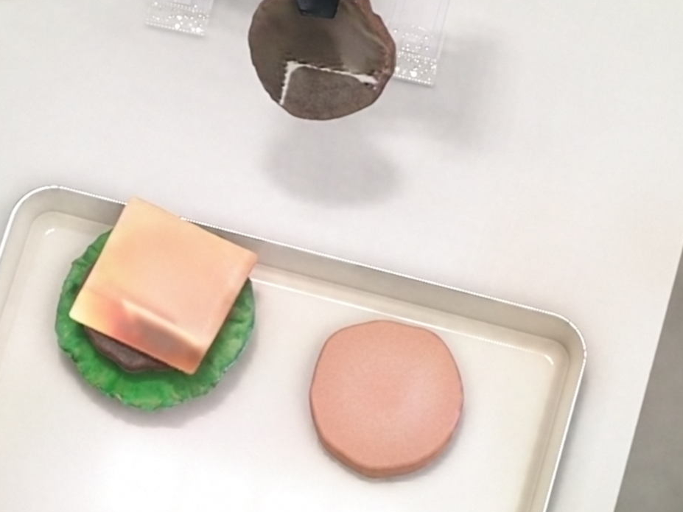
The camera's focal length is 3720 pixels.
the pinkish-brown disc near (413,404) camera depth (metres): 2.23
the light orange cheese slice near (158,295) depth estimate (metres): 2.23
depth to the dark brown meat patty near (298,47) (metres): 2.20
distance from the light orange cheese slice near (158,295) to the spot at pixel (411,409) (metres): 0.17
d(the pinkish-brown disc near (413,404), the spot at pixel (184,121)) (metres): 0.24
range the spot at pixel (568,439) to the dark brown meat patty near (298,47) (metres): 0.29
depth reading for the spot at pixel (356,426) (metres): 2.23
